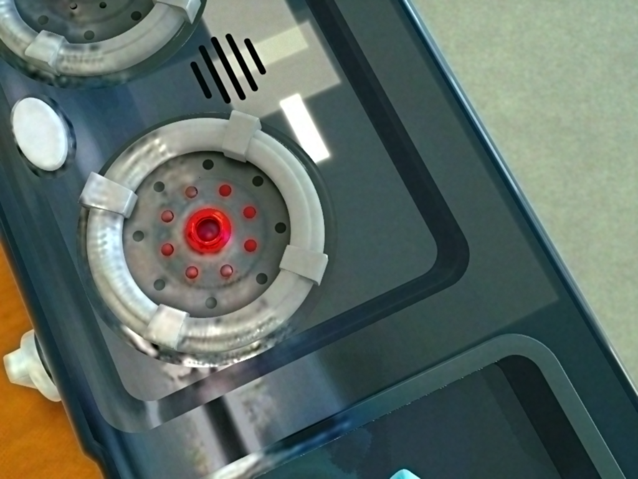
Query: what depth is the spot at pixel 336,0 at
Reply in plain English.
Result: From the look of it, the spot at pixel 336,0 is 22.8cm from the camera.
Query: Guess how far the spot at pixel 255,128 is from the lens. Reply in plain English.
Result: The depth at the spot at pixel 255,128 is 20.9cm.
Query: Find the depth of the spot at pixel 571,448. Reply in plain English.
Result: From where the picture was taken, the spot at pixel 571,448 is about 20.3cm away.
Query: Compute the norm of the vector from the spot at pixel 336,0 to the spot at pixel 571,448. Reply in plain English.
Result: The distance of the spot at pixel 336,0 from the spot at pixel 571,448 is about 18.4cm.
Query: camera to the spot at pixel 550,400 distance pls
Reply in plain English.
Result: The range from the camera to the spot at pixel 550,400 is 20.0cm.
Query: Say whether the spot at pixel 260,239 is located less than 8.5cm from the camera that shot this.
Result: no
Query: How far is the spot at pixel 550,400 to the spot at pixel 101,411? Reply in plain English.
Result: From the spot at pixel 550,400 to the spot at pixel 101,411 it is 15.0cm.
